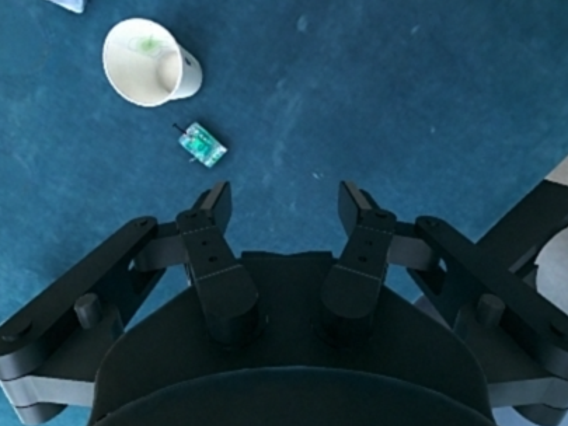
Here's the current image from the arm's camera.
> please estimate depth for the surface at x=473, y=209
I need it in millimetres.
Depth: 339 millimetres.
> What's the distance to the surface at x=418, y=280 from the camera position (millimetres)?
It's roughly 111 millimetres from the lens.
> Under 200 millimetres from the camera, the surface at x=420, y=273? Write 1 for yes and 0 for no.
1
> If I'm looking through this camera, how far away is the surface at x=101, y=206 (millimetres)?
361 millimetres, roughly.
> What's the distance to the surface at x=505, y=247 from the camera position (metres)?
0.389 metres, roughly.
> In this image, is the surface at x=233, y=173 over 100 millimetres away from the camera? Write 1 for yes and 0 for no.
1
